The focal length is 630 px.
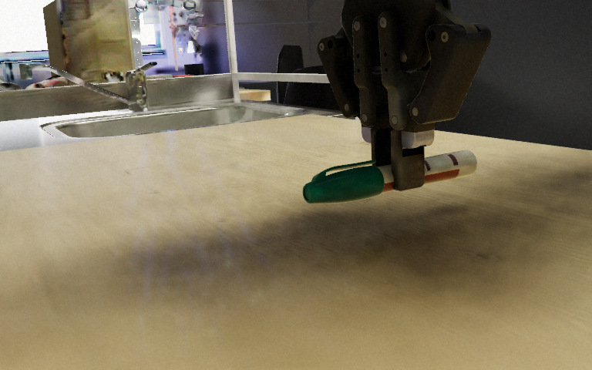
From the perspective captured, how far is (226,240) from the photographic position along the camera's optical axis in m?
0.391

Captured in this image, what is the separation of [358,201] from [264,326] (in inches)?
8.41

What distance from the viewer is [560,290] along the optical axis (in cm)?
28.5

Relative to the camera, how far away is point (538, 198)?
44.4 cm

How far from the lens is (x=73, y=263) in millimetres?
366

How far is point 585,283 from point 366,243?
12.1 cm

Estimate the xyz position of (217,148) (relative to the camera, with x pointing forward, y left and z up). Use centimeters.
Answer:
(76.5, 9.5, 4.4)

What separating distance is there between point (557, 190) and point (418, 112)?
164mm

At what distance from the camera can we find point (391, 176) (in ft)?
1.288

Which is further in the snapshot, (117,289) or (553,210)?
(553,210)

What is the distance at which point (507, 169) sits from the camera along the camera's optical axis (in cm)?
54.3

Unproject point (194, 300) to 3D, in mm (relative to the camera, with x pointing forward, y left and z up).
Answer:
(300, 48, -55)

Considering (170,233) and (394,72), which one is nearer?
(394,72)

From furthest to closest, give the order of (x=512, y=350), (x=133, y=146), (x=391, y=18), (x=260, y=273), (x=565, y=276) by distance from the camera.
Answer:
(x=133, y=146) > (x=391, y=18) > (x=260, y=273) > (x=565, y=276) > (x=512, y=350)

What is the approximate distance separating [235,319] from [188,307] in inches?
1.10

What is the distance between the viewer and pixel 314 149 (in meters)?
0.715

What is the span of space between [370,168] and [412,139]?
0.031 metres

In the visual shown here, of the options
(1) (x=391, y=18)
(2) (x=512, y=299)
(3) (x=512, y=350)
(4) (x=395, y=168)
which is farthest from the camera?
(4) (x=395, y=168)

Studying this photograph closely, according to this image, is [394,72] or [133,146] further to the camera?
[133,146]

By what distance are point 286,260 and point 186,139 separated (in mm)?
547

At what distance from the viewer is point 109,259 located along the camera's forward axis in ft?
1.211

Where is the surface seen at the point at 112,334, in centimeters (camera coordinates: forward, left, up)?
(26.8, 7.8, -6.4)

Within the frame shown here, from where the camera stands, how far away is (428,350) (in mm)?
238
